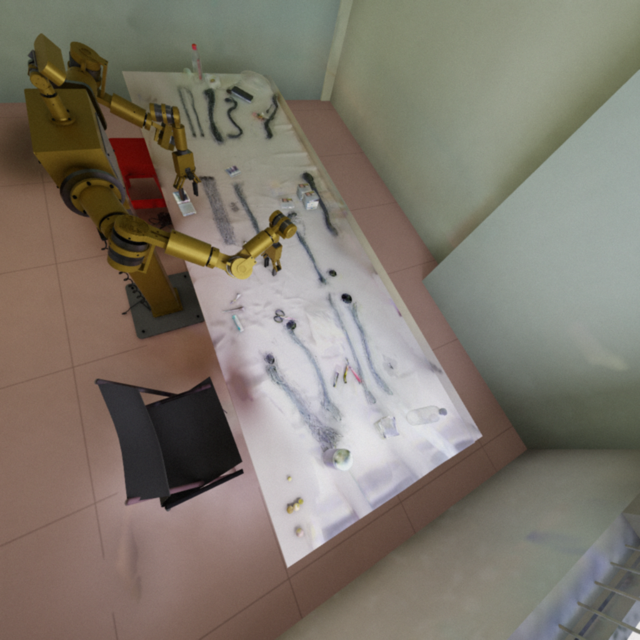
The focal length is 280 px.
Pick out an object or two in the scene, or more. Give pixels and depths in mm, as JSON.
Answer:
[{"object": "small cylindrical container", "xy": [335, 458], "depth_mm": 1005}, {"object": "black folding chair", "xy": [196, 452], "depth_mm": 1471}]

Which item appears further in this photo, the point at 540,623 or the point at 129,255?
the point at 540,623

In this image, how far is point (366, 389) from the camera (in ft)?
4.357

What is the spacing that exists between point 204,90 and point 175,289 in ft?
4.674

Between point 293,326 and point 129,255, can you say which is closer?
point 129,255

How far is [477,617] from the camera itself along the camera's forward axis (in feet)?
3.466

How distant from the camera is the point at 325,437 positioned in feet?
3.929

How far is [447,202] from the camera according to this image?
8.318 ft

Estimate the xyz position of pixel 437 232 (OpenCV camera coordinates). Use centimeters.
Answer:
(114.6, -85.9, 273.0)

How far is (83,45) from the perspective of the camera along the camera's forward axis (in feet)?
3.600

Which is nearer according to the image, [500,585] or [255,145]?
[500,585]

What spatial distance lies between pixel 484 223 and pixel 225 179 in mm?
1768

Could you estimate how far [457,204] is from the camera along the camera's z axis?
245.3 centimetres

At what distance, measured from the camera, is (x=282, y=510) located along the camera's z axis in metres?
1.059

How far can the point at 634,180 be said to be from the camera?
1.296m

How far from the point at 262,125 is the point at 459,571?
2.836 m

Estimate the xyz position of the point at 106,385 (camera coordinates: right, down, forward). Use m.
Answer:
(-0.874, 0.267, 1.143)

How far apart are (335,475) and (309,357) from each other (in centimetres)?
51.0
